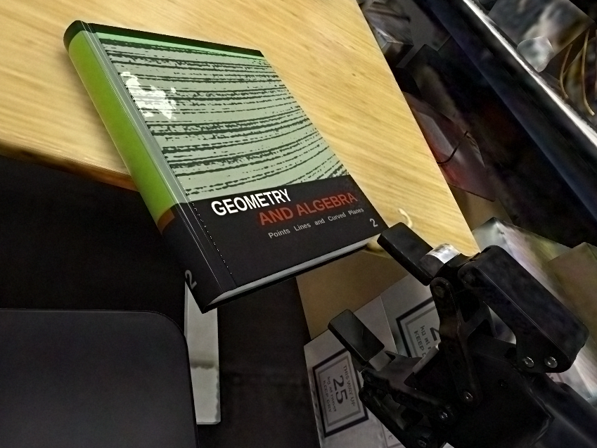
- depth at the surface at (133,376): 0.181 meters
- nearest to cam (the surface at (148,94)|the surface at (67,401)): the surface at (67,401)
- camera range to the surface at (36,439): 0.150 meters
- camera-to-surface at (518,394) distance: 0.210 meters
